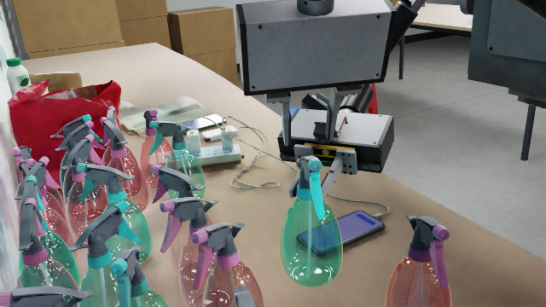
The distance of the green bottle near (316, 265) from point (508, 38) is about 49.5 centimeters.
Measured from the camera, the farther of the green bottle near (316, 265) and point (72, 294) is the green bottle near (316, 265).
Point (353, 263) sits 80.1 centimeters from the camera.
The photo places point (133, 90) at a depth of 181.7 centimeters.
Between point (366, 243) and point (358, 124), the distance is 26.8 centimeters.
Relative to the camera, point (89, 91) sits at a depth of 113.7 centimeters.
